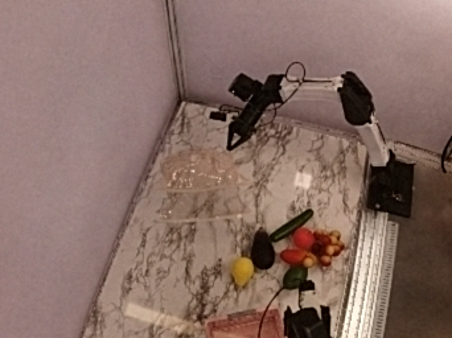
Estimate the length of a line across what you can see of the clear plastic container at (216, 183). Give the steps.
Real size ≈ 26.3 cm
Edge pixels: (152, 188), (252, 181)
Size in the image = √((252 - 152)² + (188 - 181)²) = 100 px
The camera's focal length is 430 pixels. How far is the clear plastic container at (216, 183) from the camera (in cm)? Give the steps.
Depth = focal length × real size / size in the image = 430 × 26.3 / 100 = 113.1 cm
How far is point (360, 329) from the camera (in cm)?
120.2
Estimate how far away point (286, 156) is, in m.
1.46
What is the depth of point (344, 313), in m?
1.23
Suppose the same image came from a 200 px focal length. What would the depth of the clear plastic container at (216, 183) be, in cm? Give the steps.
Depth = focal length × real size / size in the image = 200 × 26.3 / 100 = 52.6 cm
